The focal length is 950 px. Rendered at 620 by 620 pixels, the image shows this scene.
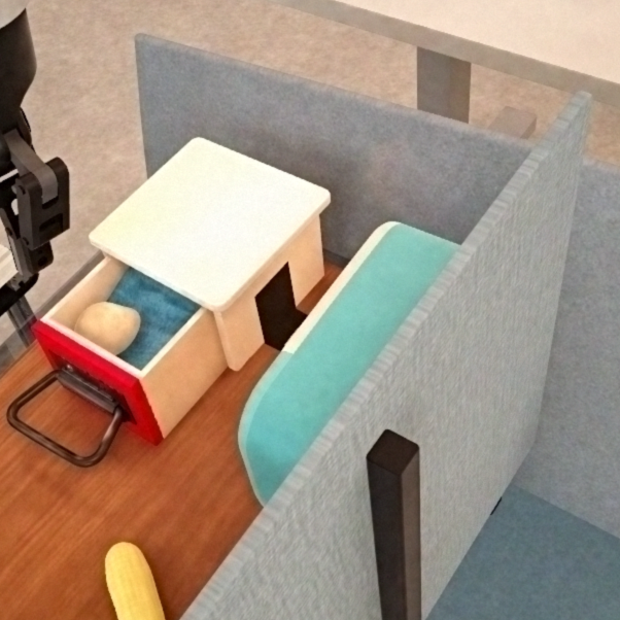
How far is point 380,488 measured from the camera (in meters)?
0.49

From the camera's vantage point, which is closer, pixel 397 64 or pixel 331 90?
pixel 331 90

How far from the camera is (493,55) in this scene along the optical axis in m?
0.97

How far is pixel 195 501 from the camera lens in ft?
2.41

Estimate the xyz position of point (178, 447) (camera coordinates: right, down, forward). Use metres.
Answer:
(-0.107, 0.112, 0.766)

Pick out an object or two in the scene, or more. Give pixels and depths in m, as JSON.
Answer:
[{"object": "yellow corn", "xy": [148, 617], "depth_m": 0.646}, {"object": "white drawer cabinet", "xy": [270, 227], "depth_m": 0.773}, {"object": "red fronted drawer", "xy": [138, 401], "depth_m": 0.719}]

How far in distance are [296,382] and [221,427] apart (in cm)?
17.9

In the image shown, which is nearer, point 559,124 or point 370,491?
point 370,491

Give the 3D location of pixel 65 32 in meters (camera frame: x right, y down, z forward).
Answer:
(-0.607, -0.688, 2.338)

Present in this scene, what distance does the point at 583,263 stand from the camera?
0.77 metres

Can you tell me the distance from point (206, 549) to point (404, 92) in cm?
152.9

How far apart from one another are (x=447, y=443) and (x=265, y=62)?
1715 mm

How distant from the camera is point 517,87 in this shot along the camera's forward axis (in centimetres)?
203.4

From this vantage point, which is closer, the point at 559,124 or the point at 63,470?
the point at 559,124

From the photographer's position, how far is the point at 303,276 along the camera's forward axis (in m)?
0.83

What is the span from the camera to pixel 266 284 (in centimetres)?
78.4

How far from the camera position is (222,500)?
73.2 centimetres

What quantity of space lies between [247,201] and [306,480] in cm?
41.3
